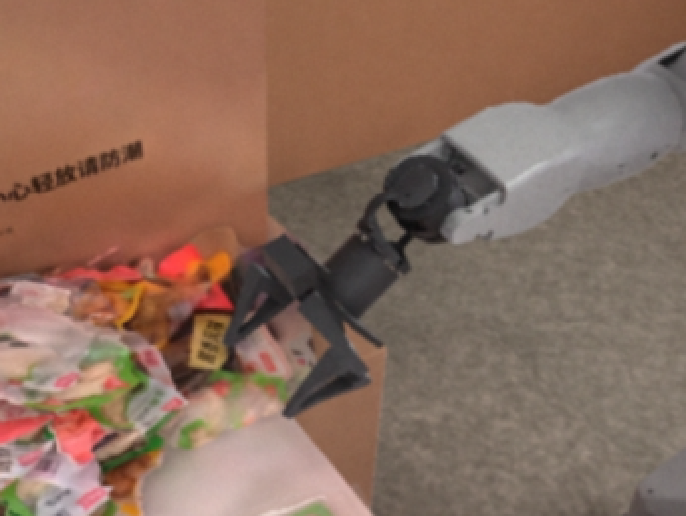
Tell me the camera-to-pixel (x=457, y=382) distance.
In this image, the depth of pixel (x=457, y=382) is roughly 7.1 ft.
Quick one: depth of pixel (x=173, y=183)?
In camera coordinates, pixel (x=173, y=183) has a depth of 3.9 ft.
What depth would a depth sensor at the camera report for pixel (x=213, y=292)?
Looking through the camera, pixel (x=213, y=292) is about 3.9 ft away.
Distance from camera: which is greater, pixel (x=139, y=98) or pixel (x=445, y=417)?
Ranking pixel (x=139, y=98) and pixel (x=445, y=417) by depth, the farther comes out as pixel (x=445, y=417).
